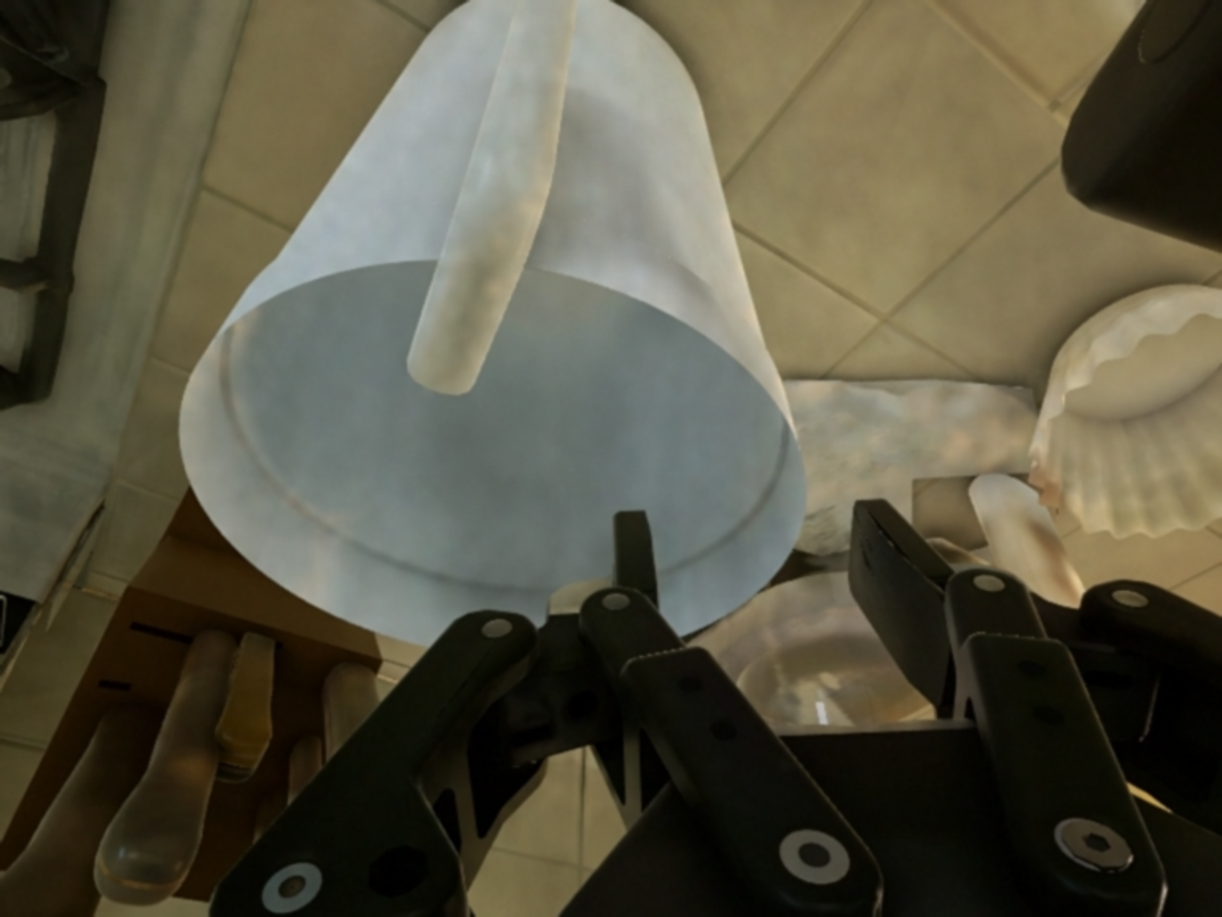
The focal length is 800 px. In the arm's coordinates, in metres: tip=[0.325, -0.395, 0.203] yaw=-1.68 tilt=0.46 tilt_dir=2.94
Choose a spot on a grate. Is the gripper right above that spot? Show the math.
Grate: pixel (51, 258)
Where the gripper would land: (687, 124)
Gap right in the image ~ -0.305 m
Gap up in the image ~ -0.063 m
Image right, in the arm's axes = (cos(yaw), sin(yaw)) = (cos(-1.68), sin(-1.68)) = (-0.109, -0.994)
Image up, in the arm's axes = (-sin(yaw), cos(yaw)) = (0.994, -0.109)
Move = gap right * image right + gap up * image up = -0.305 * (-0.109, -0.994) + (-0.063) * (0.994, -0.109) = (-0.029, 0.310) m
Target = tip + move = (0.325, -0.395) + (-0.029, 0.310) = (0.296, -0.085) m
Distance to move = sqrt((-0.029)**2 + 0.310**2) = 0.311 m
Lined up (within 0.02 m)? 0.311 >= 0.02, so no
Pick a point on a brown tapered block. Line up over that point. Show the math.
Brown tapered block: pixel (244, 707)
Where the gripper would land: (687, 124)
Gap right in the image ~ -0.148 m
Gap up in the image ~ -0.096 m
Image right, in the arm's axes = (cos(yaw), sin(yaw)) = (cos(-1.68), sin(-1.68)) = (-0.109, -0.994)
Image up, in the arm's axes = (-sin(yaw), cos(yaw)) = (0.994, -0.109)
Move = gap right * image right + gap up * image up = -0.148 * (-0.109, -0.994) + (-0.096) * (0.994, -0.109) = (-0.079, 0.158) m
Target = tip + move = (0.325, -0.395) + (-0.079, 0.158) = (0.246, -0.237) m
Distance to move = sqrt((-0.079)**2 + 0.158**2) = 0.177 m
Lined up already (within 0.02 m)? 0.177 >= 0.02, so no
